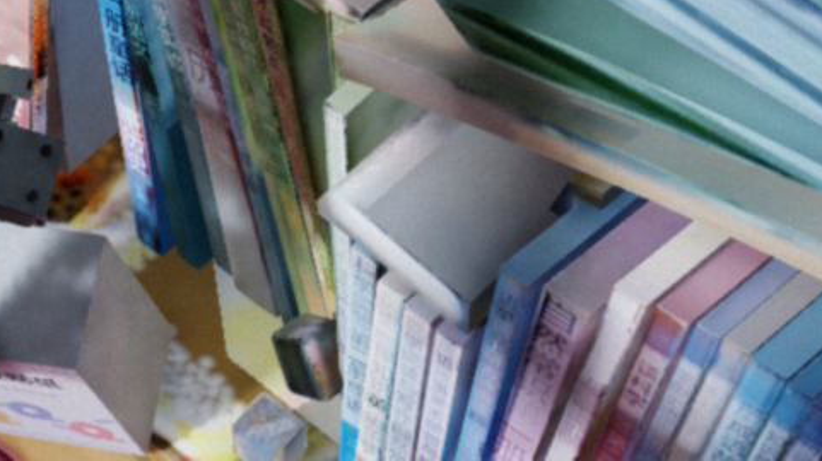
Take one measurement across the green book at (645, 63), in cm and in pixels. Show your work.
True size ≈ 2.7 cm
Endpoints: (618, 112), (663, 34)
Size in the image = √((663 − 618)² + (112 − 34)²) = 90 px
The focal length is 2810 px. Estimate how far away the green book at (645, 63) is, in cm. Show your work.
Depth = focal length × true size / size in the image = 2810 × 2.7 / 90 = 84.3 cm
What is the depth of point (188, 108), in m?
1.05
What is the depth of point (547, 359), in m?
0.87
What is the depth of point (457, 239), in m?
0.90
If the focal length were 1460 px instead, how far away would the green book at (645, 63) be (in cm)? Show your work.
Depth = focal length × true size / size in the image = 1460 × 2.7 / 90 = 43.8 cm
